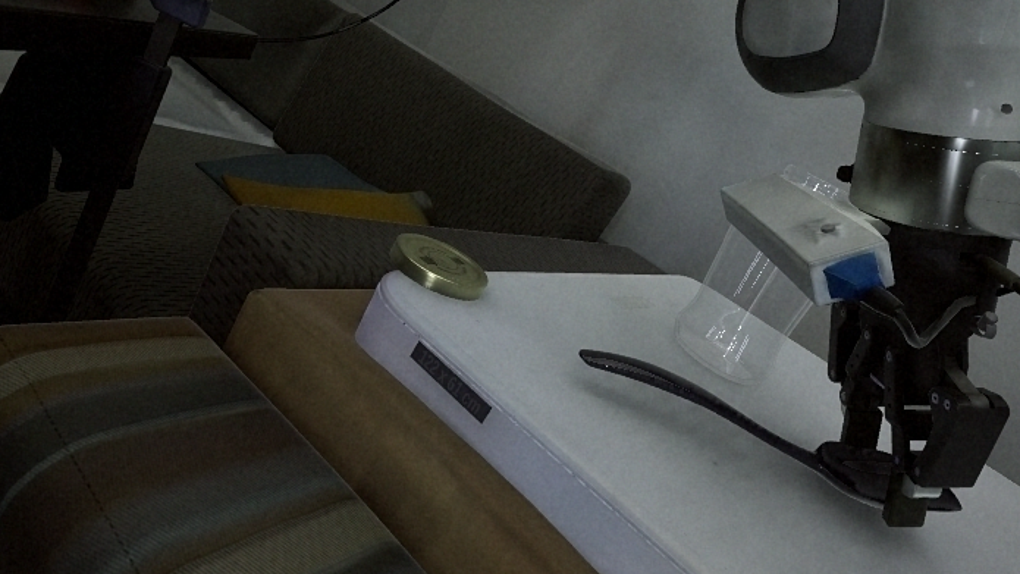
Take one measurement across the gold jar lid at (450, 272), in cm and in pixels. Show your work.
True size ≈ 6.4 cm
Opposite edges: (393, 244), (484, 289)
Size in pixels = √((484 − 393)² + (289 − 244)²) = 102 px
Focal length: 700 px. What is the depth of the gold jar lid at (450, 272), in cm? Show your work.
Distance from the camera = focal length × true size / size in pixels = 700 × 6.4 / 102 = 43.9 cm
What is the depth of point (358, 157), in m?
1.211
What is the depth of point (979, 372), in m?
0.913
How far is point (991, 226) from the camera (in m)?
0.329
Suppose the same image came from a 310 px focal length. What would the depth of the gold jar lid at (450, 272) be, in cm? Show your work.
Distance from the camera = focal length × true size / size in pixels = 310 × 6.4 / 102 = 19.5 cm
